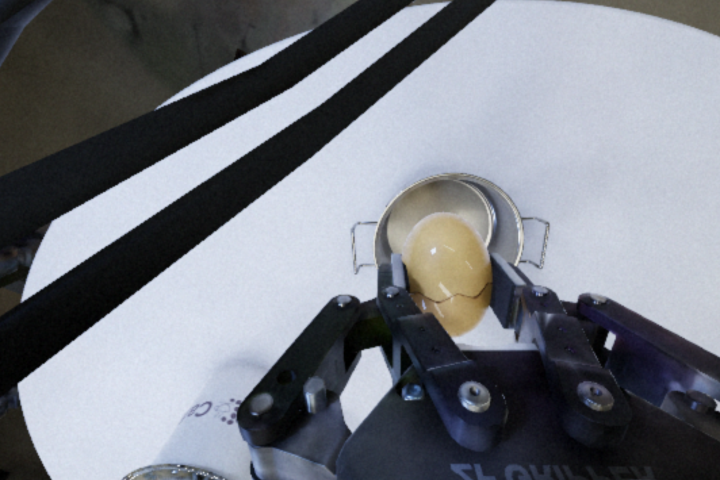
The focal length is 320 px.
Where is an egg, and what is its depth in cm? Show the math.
Location: (459, 250)
Opposite edges: (434, 213), (455, 294)
Size in pixels = √((455 − 434)² + (294 − 213)²) = 84 px
Physical size ≈ 3.8 cm
Depth = focal length × physical size ÷ size in pixels = 320 × 3.8 ÷ 84 = 14.5 cm
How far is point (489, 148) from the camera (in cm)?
21.6
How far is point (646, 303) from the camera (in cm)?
26.0
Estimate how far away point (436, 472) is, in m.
0.061
